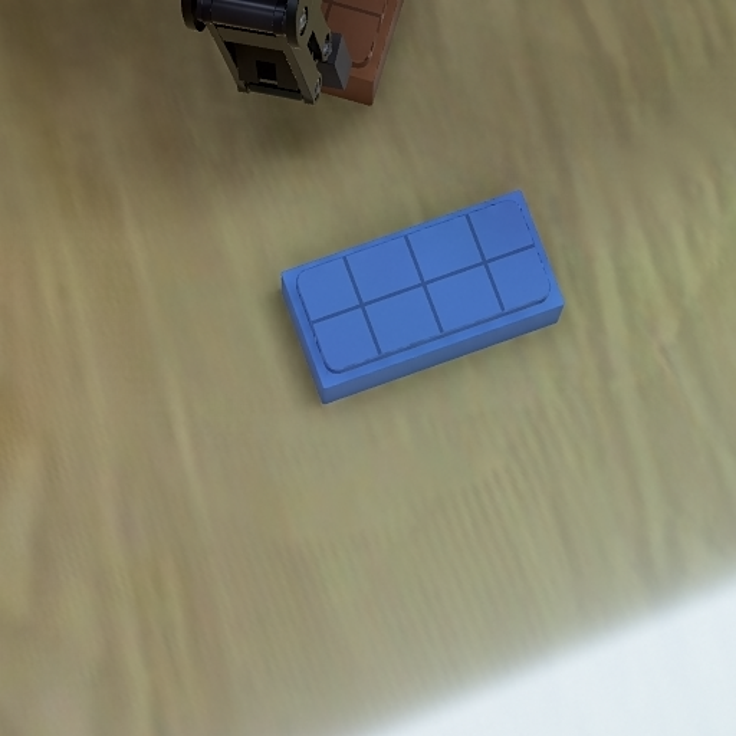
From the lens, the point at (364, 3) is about 62.0 cm away.
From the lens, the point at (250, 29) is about 51.4 cm away.
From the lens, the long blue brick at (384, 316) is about 60.3 cm away.
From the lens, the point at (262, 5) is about 51.0 cm away.
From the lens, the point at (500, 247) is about 60.8 cm away.
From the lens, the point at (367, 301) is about 60.4 cm away.
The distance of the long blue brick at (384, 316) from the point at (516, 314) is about 3.3 cm.
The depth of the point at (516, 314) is 60.9 cm.
